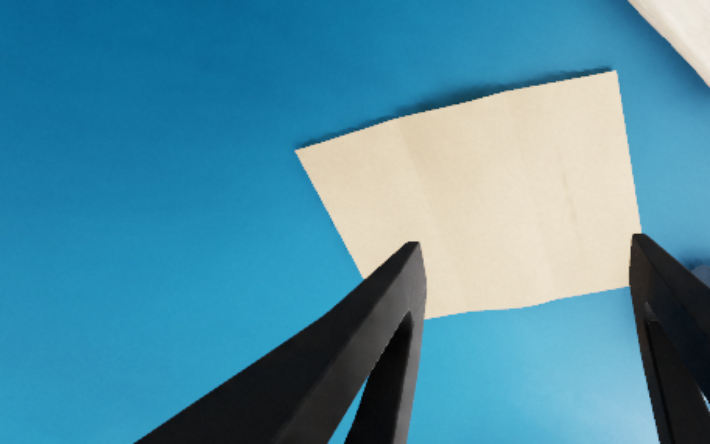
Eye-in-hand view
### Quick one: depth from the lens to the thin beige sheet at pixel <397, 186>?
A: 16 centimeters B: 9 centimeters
A

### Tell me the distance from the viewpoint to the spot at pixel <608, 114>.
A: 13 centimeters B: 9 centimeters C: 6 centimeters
A

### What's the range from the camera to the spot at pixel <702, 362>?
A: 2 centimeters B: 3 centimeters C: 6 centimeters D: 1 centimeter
C

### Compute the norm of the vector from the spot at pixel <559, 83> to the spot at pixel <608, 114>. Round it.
2 centimeters

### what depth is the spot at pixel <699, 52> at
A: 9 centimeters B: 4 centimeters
A

